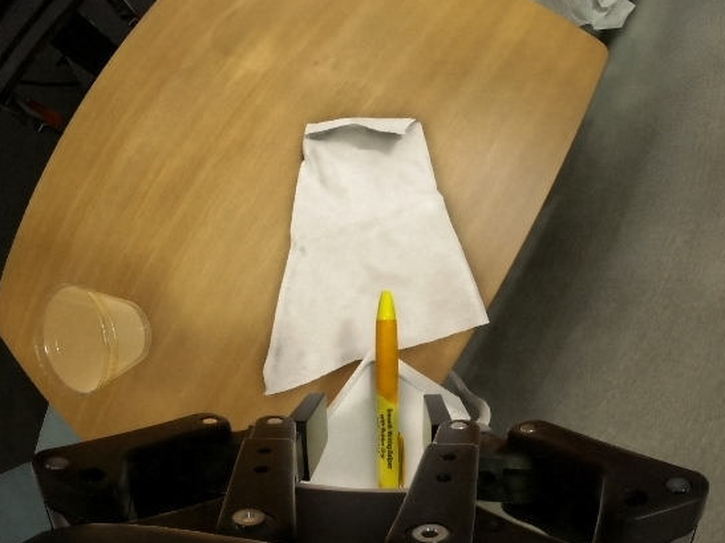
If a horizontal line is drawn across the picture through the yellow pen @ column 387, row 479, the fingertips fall above it.
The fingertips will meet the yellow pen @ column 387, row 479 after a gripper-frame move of 0.1 inches right, 2.4 inches down and 2.1 inches forward.
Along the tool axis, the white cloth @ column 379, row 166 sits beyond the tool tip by 5.7 inches.
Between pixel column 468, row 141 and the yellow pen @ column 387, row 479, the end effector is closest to the yellow pen @ column 387, row 479.
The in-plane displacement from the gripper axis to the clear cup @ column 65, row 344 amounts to 10.8 inches left and 0.5 inches down.
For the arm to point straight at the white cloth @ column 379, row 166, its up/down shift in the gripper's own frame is 5.7 inches up.
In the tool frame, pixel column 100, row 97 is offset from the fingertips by 12.5 inches left, 9.5 inches up and 6.0 inches forward.
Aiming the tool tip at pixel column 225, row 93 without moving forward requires 5.9 inches left and 8.7 inches up.
